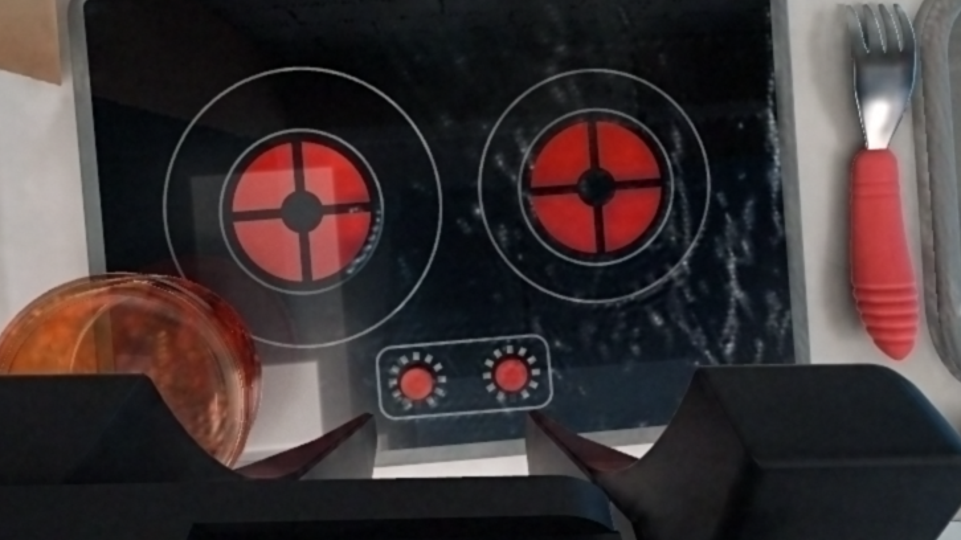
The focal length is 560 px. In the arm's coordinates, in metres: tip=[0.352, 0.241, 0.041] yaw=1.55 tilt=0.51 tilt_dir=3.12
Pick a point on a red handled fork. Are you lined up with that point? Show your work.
Red handled fork: at (880, 68)
Going straight down, the gripper lands at: (454, 358)
Gap right in the picture ≈ 0.164 m
Gap up in the picture ≈ 0.111 m
Picture right, in the arm's axes = (cos(yaw), sin(yaw)) = (cos(1.55), sin(1.55)) = (0.021, 1.000)
Picture up, in the arm's axes = (-sin(yaw), cos(yaw)) = (-1.000, 0.021)
Move = gap right × picture right + gap up × picture up = 0.164 × (0.021, 1.000) + 0.111 × (-1.000, 0.021) = (-0.108, 0.166) m
Target = tip + move = (0.352, 0.241) + (-0.108, 0.166) = (0.244, 0.407) m
Distance to move = √((-0.108)² + 0.166²) = 0.198 m
Lined up (within 0.02 m)? 0.198 ≥ 0.02, so no
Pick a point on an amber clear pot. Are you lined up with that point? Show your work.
Amber clear pot: at (252, 388)
Going straight down, the gripper lands at: (454, 358)
Gap right in the picture ≈ -0.069 m
Gap up in the picture ≈ -0.001 m
Picture right, in the arm's axes = (cos(yaw), sin(yaw)) = (cos(1.55), sin(1.55)) = (0.021, 1.000)
Picture up, in the arm's axes = (-sin(yaw), cos(yaw)) = (-1.000, 0.021)
Move = gap right × picture right + gap up × picture up = -0.069 × (0.021, 1.000) + (-0.001) × (-1.000, 0.021) = (0.000, -0.069) m
Target = tip + move = (0.352, 0.241) + (0.000, -0.069) = (0.352, 0.172) m
Distance to move = √(0.000² + (-0.069)²) = 0.069 m
Lined up (within 0.02 m)? 0.069 ≥ 0.02, so no
